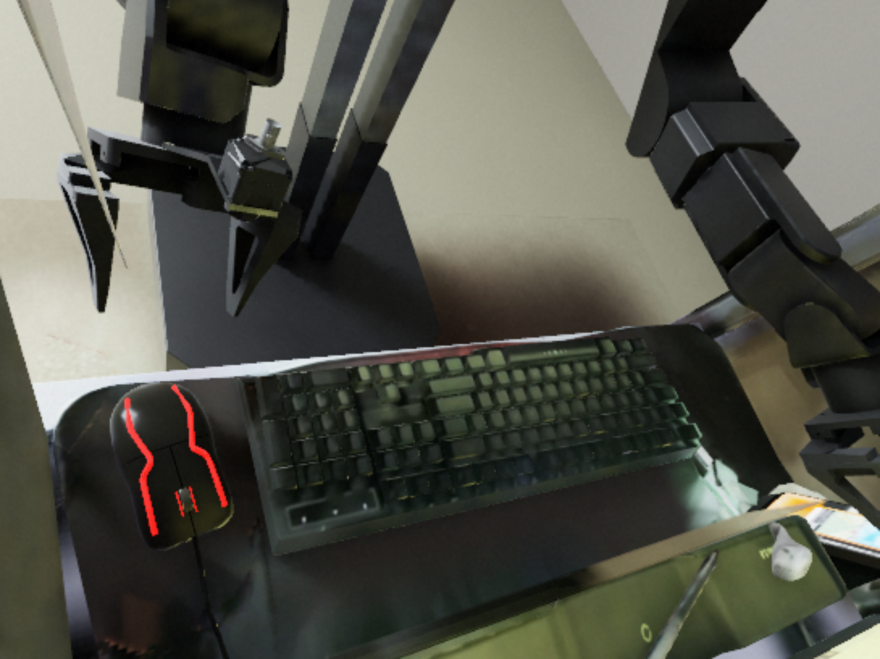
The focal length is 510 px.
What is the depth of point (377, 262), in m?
1.234
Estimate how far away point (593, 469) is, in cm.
48.4
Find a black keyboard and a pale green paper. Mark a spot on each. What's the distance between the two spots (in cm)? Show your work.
Black keyboard: pixel (386, 454), depth ≈ 41.1 cm
Pale green paper: pixel (737, 496), depth ≈ 55.3 cm
Offset in the image plane ≈ 38.9 cm
Depth offset = 55.3 - 41.1 = 14.2 cm
Straight-line distance = √(offset in the image plane² + depth offset²) = √(38.9² + 14.2²) = 41.4 cm
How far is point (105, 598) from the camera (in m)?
0.332
